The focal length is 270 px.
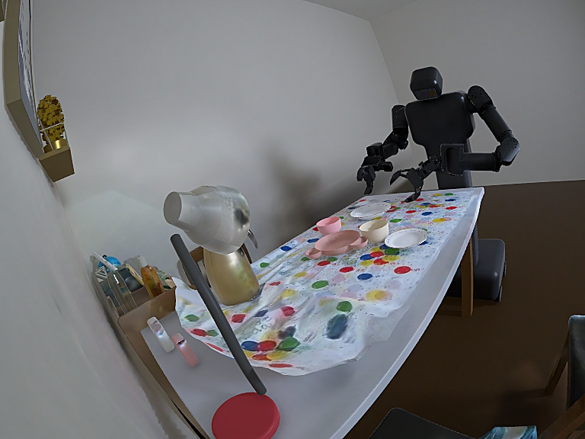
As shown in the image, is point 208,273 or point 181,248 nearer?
point 181,248

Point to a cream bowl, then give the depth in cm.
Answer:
[373,232], 90.5 cm

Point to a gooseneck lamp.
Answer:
[254,416]

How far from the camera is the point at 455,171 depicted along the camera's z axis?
37.40 inches

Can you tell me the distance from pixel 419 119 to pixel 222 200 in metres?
1.132

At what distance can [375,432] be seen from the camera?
0.530 m

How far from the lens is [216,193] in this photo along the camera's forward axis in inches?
18.29

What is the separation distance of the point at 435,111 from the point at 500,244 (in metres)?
0.970

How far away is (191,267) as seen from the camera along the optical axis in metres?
0.377

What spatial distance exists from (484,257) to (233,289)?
1.423 metres

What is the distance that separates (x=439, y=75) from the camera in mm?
1031

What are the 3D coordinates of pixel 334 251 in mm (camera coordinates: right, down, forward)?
(144, 108, 917)

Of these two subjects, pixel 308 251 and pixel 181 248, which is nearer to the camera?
pixel 181 248

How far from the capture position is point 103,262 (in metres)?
1.086

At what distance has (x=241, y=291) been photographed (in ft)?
2.565

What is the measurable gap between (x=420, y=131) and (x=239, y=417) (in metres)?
1.350

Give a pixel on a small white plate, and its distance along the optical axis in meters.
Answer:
(410, 234), 0.892 meters

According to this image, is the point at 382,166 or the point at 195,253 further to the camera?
the point at 195,253

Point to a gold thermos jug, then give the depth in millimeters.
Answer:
[230,289], 771 millimeters

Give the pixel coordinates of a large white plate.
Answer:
[384, 206]

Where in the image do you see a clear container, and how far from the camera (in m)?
(126,306), 0.809 m

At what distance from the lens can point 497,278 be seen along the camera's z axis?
1.171 m

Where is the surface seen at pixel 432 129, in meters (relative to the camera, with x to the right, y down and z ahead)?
(0.680, -0.439, 1.159)
